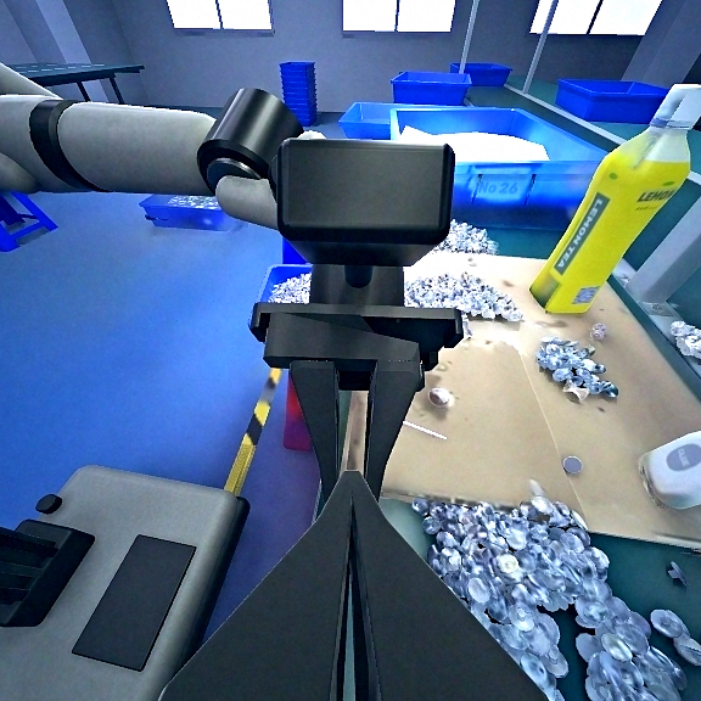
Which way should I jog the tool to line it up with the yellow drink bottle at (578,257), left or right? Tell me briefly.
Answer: Easy: right.
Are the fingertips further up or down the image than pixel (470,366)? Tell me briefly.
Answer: The fingertips are further down in the image.
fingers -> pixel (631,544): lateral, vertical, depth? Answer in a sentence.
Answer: That's 21.3cm right, 13.0cm down and 8.1cm forward.
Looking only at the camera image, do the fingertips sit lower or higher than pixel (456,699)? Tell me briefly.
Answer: In the camera image, the fingertips appear higher than pixel (456,699).
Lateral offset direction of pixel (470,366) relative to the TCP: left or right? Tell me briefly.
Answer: Right, I think.
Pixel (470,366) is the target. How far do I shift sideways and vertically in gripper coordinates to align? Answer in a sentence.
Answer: Shift 13.1cm right and 3.8cm down.
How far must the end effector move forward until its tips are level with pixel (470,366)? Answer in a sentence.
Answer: It's 21.5cm.
